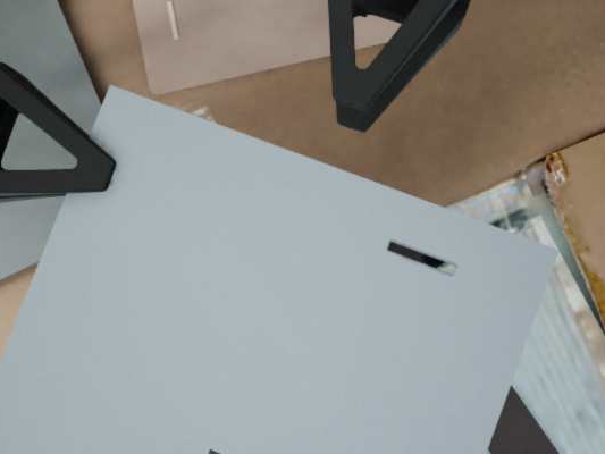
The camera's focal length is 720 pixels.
<question>Determine whether the spot at pixel <301, 104> is positioned farther from the camera than the spot at pixel <92, 310>.</question>
<answer>Yes</answer>
<question>The spot at pixel <366, 27> farther than the spot at pixel <259, 244> by? Reply in plain English.</question>
<answer>The depth of the spot at pixel <366, 27> exceeds that of the spot at pixel <259, 244> by 209 millimetres.</answer>
<question>Camera distance of the spot at pixel <597, 6>? Reply in plain English.</question>
<answer>The camera is separated from the spot at pixel <597, 6> by 512 millimetres.</answer>
<question>Could you tell me how far apart the spot at pixel <547, 313> and the spot at pixel <597, 6> really are? Reply in plain English.</question>
<answer>The distance separating the spot at pixel <547, 313> and the spot at pixel <597, 6> is roughly 220 millimetres.</answer>
<question>Compared with the spot at pixel <547, 313>, is the spot at pixel <386, 249> closer to the camera?</question>
<answer>Yes</answer>
